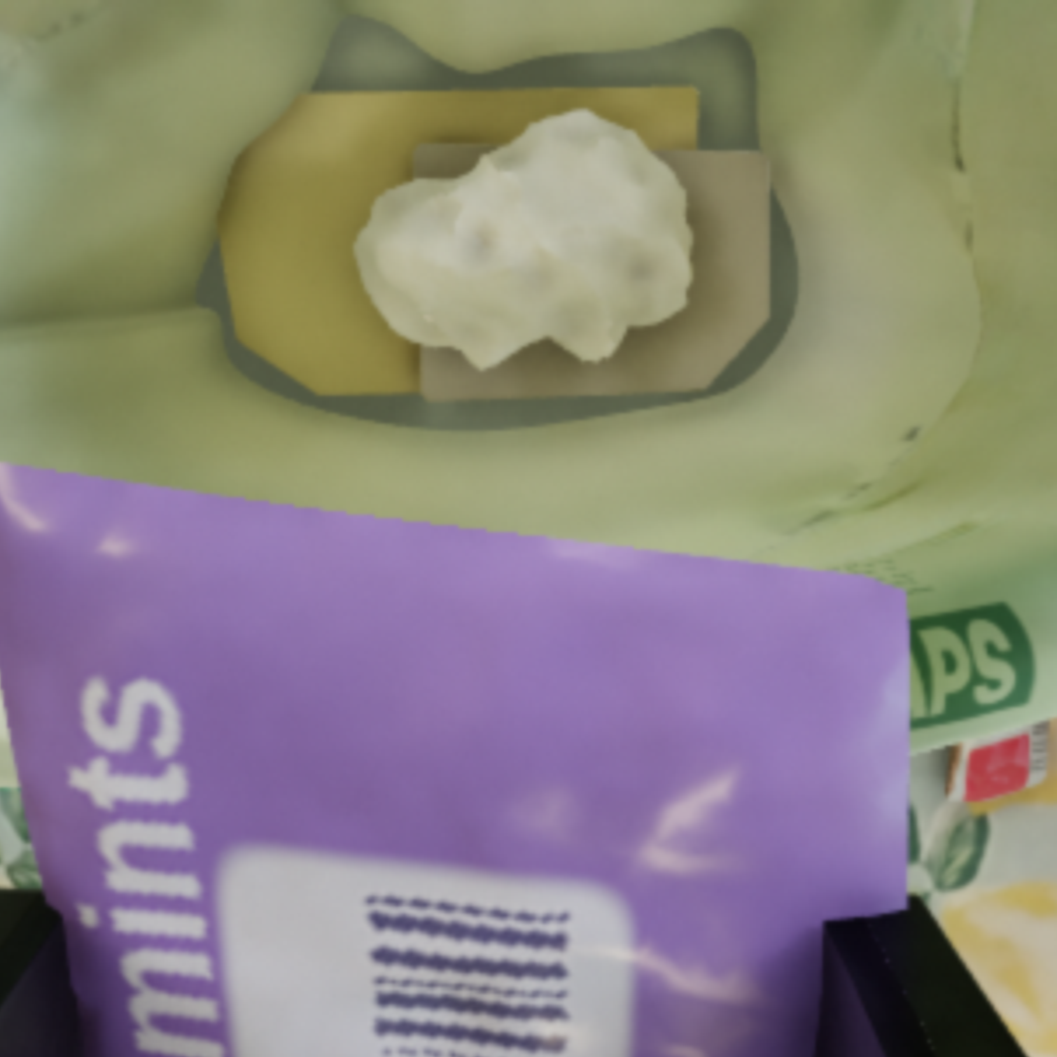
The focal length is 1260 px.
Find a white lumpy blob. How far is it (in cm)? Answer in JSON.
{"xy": [572, 211], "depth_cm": 30.1}
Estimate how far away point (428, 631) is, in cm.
6.9
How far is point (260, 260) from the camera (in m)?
0.362
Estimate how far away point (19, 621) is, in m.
0.070
